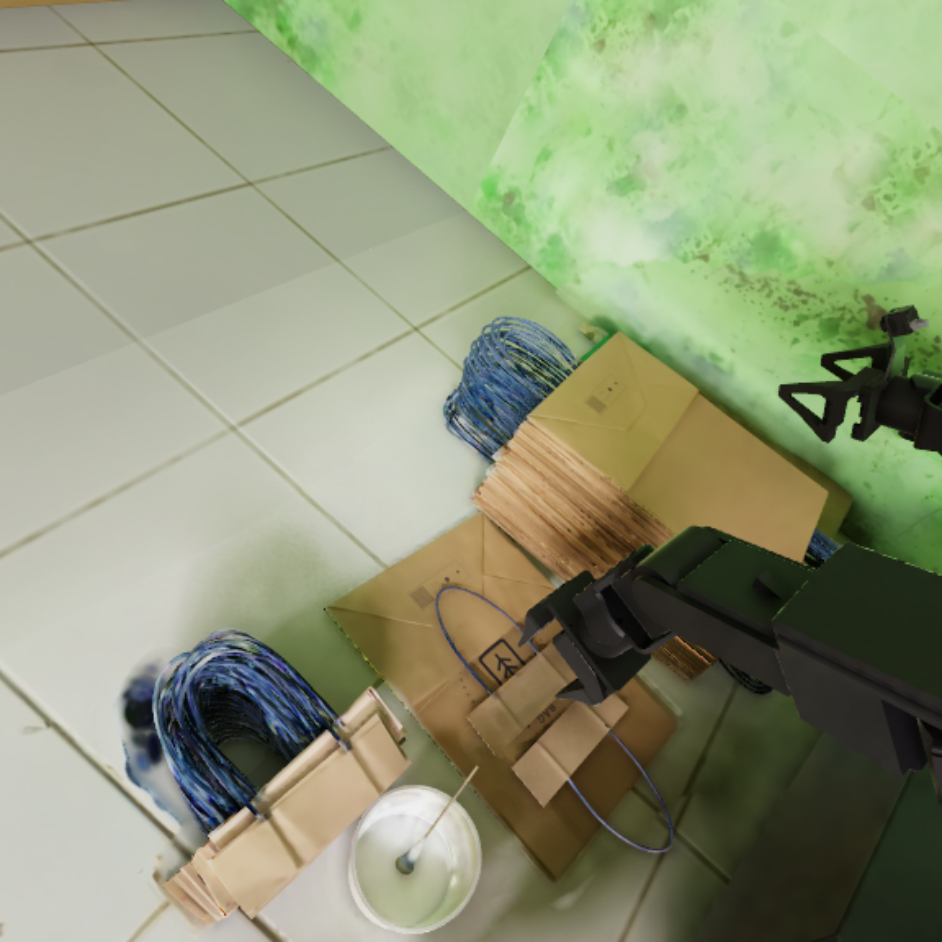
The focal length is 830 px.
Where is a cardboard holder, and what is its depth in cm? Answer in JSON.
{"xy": [260, 861], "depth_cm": 55.8}
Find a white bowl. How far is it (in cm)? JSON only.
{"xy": [421, 903], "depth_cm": 66.1}
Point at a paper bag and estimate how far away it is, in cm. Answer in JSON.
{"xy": [614, 424], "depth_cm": 90.2}
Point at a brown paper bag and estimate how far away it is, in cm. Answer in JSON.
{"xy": [370, 614], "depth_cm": 80.3}
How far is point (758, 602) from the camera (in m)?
0.560
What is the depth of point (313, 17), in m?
1.318
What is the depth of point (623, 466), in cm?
86.2
